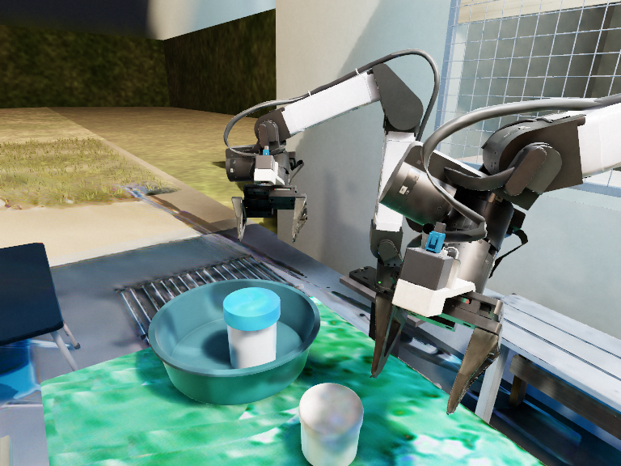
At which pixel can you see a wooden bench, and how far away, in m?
[590, 364], 0.936 m

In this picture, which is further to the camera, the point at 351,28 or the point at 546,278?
the point at 351,28

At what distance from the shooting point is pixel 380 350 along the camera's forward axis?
0.358 m

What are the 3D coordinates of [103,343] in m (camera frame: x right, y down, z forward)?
(-0.888, 0.473, 1.631)

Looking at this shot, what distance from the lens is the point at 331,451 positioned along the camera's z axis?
0.425 metres

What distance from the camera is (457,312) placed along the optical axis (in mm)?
328

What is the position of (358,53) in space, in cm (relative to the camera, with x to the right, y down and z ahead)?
(22.5, -83.8, 178.1)

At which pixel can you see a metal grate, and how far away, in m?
(180,276), 2.150 m

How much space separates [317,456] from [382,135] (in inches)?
60.58

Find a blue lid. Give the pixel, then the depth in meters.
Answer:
[247,316], 0.536 meters

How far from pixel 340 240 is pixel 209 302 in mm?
1499

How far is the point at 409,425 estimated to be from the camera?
50.1cm

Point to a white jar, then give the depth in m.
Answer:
[335, 408], 0.439 m

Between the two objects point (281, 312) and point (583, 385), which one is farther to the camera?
point (583, 385)

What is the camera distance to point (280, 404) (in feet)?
1.744

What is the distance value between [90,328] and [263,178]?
1527 mm

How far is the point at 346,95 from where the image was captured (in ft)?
2.284

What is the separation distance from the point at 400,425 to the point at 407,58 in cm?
147.4

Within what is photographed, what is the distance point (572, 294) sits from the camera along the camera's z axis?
124.0 cm

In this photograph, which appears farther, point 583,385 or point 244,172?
point 583,385

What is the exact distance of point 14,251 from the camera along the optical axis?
1.411 m
